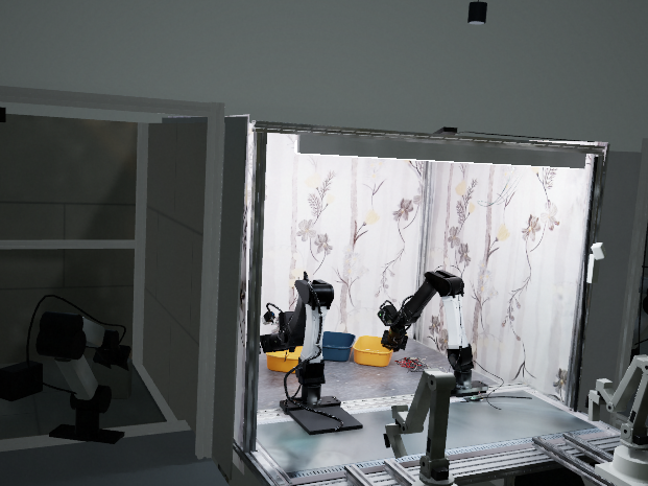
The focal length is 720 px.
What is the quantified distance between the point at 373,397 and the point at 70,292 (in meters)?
1.232

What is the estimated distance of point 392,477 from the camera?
193.9 cm

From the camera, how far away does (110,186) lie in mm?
2776

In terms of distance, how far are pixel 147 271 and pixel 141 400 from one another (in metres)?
0.585

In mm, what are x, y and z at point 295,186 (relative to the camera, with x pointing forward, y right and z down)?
(3138, -123, -247)

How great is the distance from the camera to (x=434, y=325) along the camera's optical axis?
3.374 m

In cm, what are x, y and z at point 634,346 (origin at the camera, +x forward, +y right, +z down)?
(294.6, 128.1, 42.5)

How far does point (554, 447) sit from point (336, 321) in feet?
4.425

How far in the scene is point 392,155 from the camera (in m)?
2.063

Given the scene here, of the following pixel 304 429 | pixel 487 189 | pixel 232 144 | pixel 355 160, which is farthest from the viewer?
pixel 355 160

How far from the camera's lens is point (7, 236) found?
2649mm

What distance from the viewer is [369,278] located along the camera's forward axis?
11.038 ft

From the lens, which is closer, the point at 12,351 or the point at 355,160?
the point at 12,351

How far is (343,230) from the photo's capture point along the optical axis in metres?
3.270

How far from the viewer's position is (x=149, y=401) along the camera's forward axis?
7.842 feet

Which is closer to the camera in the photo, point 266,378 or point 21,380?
point 21,380

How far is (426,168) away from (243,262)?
62.07 inches

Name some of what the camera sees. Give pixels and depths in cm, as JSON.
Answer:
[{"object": "yellow tray", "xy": [363, 353], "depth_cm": 290.6}]
